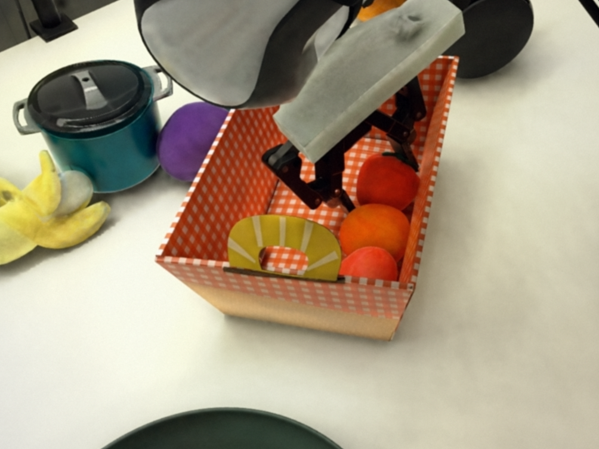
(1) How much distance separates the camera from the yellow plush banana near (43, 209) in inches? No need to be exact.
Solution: 25 in.
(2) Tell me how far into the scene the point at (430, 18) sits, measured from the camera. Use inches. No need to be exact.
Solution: 18 in.
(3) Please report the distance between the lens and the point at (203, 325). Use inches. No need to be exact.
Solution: 23 in.
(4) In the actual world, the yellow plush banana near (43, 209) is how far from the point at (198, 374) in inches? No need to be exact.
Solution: 8 in.
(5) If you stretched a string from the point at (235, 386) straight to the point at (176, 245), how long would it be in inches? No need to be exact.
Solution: 5 in.
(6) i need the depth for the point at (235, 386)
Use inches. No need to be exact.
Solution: 22 in.
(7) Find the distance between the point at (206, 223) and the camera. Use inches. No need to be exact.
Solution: 22 in.
